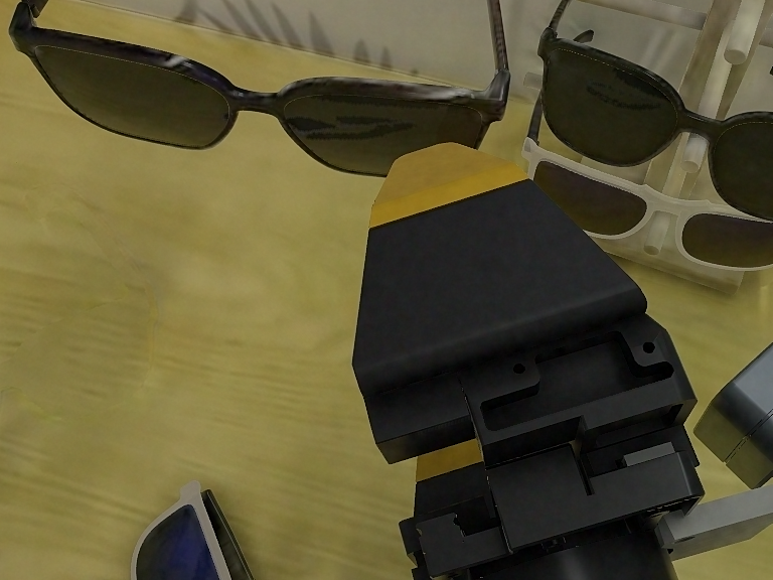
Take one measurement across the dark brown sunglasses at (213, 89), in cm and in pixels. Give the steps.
Real span: about 14.2 cm
Opposite edges: (51, 89), (509, 89)
Apparent span = 509 - 51 = 458 px
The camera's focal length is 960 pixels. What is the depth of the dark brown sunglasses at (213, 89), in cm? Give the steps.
Distance from the camera = focal length * real span / apparent span = 960 * 14.2 / 458 = 29.8 cm
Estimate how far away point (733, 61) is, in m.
0.328
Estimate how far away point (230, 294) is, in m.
0.509
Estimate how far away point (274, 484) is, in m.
0.456
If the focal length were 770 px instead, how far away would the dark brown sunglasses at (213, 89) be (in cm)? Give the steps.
Distance from the camera = focal length * real span / apparent span = 770 * 14.2 / 458 = 23.9 cm
